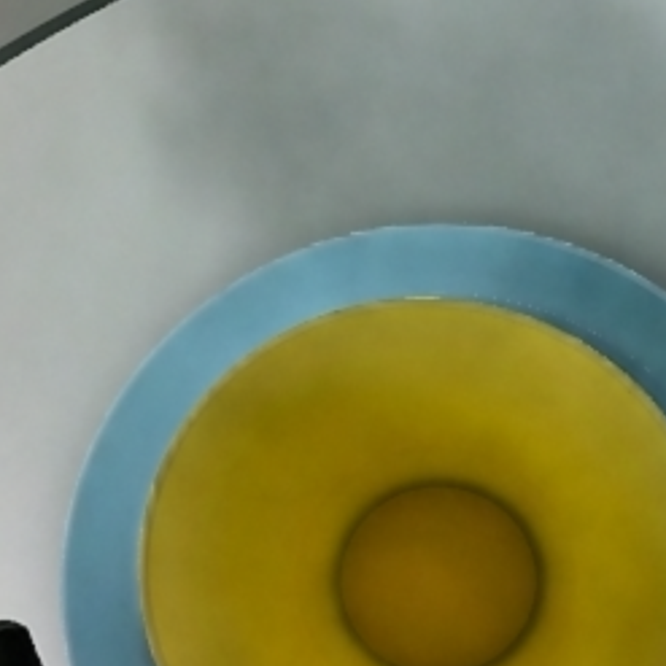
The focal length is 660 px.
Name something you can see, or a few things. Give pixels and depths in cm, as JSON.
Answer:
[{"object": "yellow cup", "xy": [376, 564], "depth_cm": 15.6}]

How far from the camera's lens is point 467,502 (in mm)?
158

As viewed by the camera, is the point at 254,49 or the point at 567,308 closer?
the point at 567,308

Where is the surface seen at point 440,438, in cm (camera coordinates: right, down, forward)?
(2.2, 2.2, 13.7)

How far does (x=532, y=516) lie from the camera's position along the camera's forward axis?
0.15 m

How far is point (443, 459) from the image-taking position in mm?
148

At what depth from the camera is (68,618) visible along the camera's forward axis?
0.14 metres

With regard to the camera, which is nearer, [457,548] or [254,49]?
[457,548]

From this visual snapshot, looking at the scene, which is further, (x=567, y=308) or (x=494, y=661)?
(x=567, y=308)

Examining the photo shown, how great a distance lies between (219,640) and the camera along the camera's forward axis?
95 millimetres

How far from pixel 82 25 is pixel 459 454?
0.25 meters

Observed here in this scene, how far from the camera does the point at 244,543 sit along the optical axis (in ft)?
0.37

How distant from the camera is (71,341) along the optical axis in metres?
0.20

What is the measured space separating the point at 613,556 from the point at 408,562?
6.0 centimetres

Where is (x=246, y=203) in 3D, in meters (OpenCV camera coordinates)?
(-0.028, -0.041, 0.209)

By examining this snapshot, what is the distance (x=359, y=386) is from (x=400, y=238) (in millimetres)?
70

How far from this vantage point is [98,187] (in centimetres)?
22.2

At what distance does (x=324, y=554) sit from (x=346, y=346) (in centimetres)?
7.2
